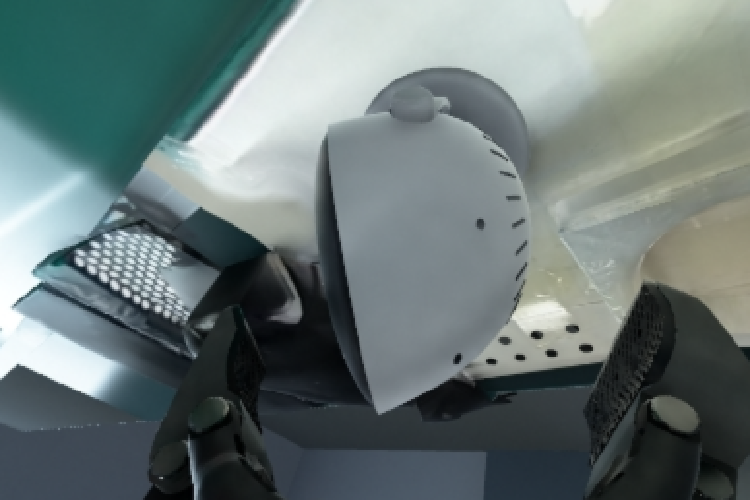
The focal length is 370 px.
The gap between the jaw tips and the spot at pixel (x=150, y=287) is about 15.5 inches.
